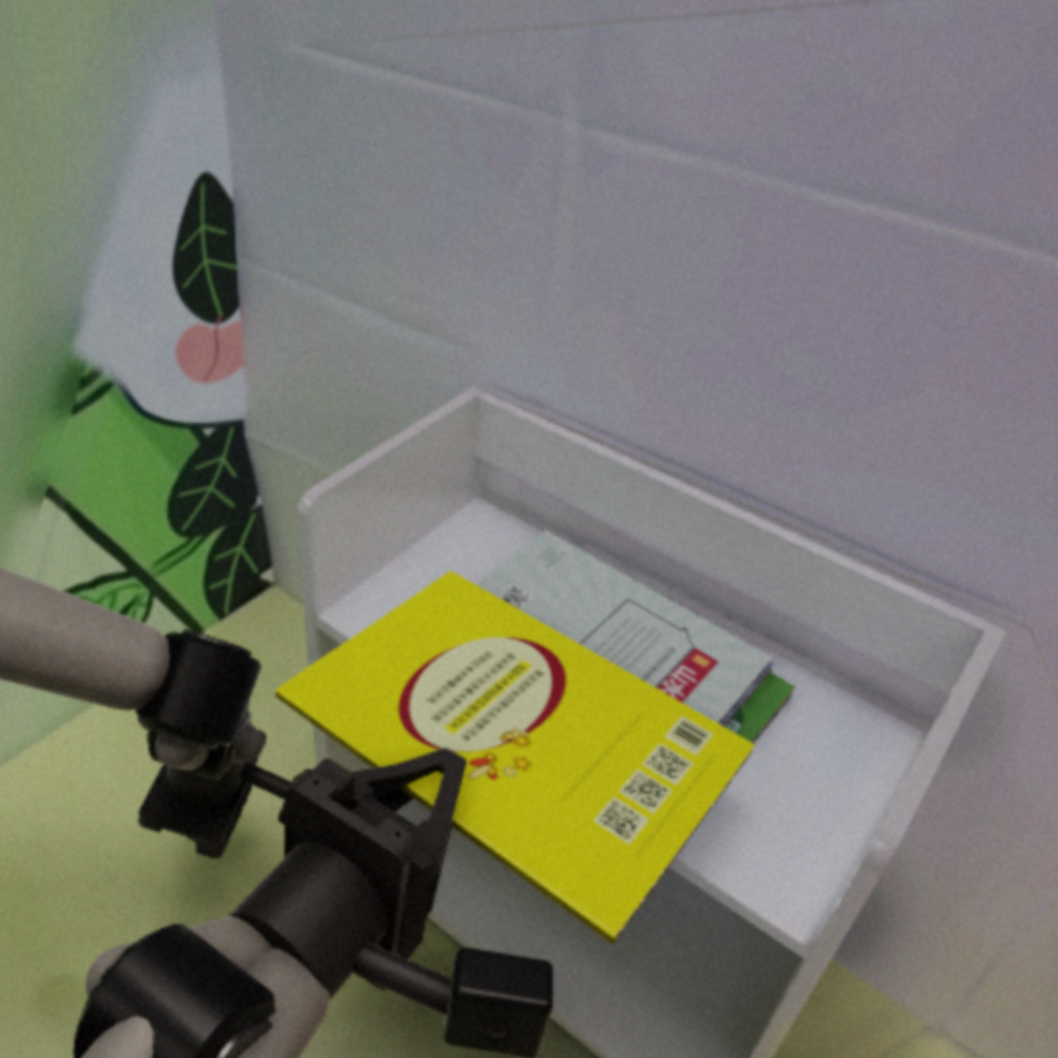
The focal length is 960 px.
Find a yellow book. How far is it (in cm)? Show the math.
Position in the image: (564, 737)
Edges: (377, 620), (684, 845)
Apparent span = √((684 - 377)² + (845 - 620)²) = 381 px
True span ≈ 22.2 cm
Distance from the camera = focal length · true span / apparent span = 960 · 22.2 / 381 = 55.9 cm
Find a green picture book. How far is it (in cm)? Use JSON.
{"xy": [776, 693], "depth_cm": 63.5}
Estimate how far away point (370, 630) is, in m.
0.595
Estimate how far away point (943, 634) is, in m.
0.576
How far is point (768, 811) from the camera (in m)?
0.577
